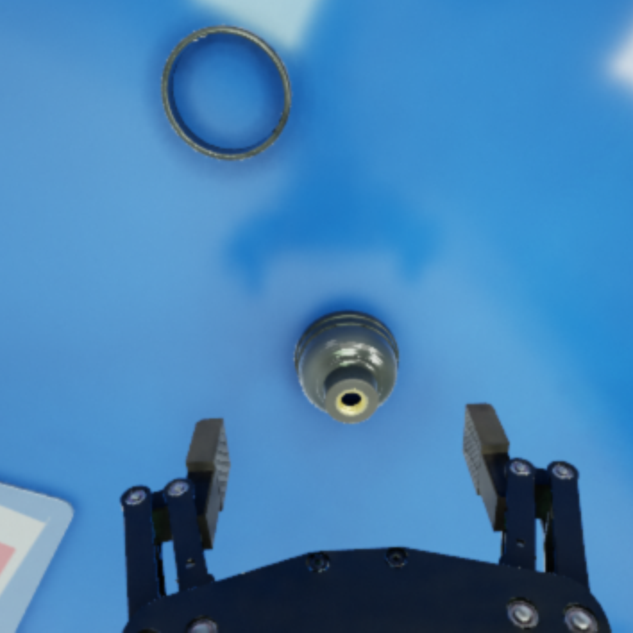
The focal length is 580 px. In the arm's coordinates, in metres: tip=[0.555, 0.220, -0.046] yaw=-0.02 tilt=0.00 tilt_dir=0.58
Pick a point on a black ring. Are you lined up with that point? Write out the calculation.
Black ring: pixel (245, 152)
Where the gripper would land: (339, 365)
Offset right in the image ~ -0.027 m
Offset up in the image ~ 0.073 m
Image right, in the arm's axes = (cos(yaw), sin(yaw)) = (cos(-0.02), sin(-0.02)) = (1.000, -0.020)
Image up, in the arm's axes = (-sin(yaw), cos(yaw)) = (0.020, 1.000)
Move = offset right * image right + offset up * image up = -0.027 * (1.000, -0.020) + 0.073 * (0.020, 1.000) = (-0.026, 0.074) m
New position = tip + move = (0.555, 0.220) + (-0.026, 0.074) = (0.529, 0.294) m
Length of the move = sqrt((-0.026)**2 + 0.074**2) = 0.078 m
Lined up (within 0.02 m)? 0.078 >= 0.02, so no
